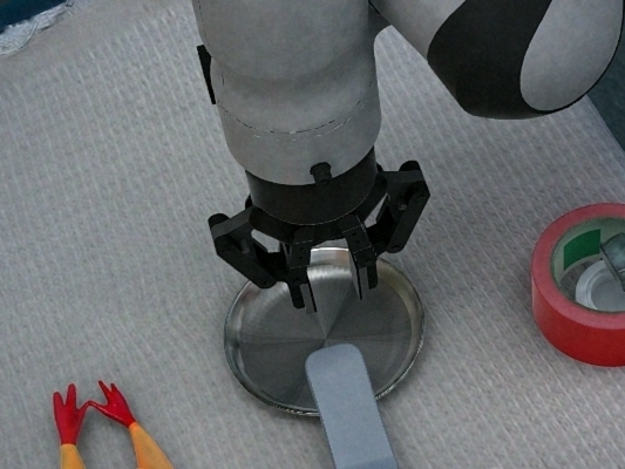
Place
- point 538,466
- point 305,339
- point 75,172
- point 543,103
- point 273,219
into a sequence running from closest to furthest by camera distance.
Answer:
point 543,103, point 273,219, point 538,466, point 305,339, point 75,172

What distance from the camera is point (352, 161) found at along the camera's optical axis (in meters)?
0.890

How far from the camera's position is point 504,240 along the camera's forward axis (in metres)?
1.158

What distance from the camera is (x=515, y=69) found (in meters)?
0.775

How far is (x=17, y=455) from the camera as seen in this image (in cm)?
109.7

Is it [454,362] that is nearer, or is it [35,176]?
[454,362]

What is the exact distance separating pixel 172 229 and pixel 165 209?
2.0 centimetres

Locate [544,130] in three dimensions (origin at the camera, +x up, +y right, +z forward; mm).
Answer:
(76, 171, 1215)

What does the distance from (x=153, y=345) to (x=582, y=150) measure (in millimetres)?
340

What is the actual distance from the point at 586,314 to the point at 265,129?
0.304 m

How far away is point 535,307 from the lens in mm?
1102

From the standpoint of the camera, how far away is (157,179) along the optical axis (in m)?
1.232

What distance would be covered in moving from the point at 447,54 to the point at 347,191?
0.151 m

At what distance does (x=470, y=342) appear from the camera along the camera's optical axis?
1.110 m

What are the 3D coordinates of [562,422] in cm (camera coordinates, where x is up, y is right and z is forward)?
(-12.1, 16.1, 106.4)

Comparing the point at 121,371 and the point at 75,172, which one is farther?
the point at 75,172

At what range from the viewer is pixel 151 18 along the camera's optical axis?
4.390ft
